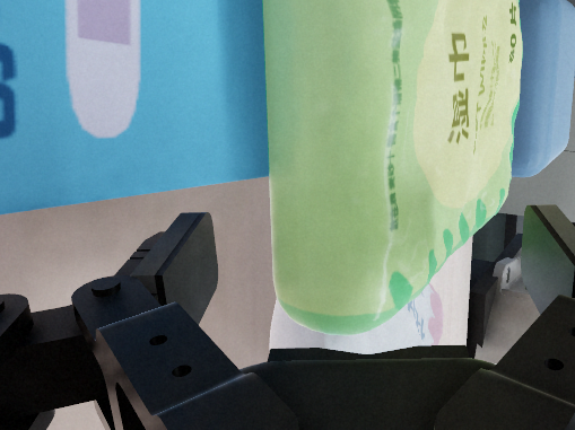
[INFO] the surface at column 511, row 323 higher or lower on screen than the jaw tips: lower
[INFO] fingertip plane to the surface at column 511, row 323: 31.0 cm
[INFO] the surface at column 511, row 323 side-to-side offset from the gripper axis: right: 13.1 cm
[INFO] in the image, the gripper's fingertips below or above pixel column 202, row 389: above
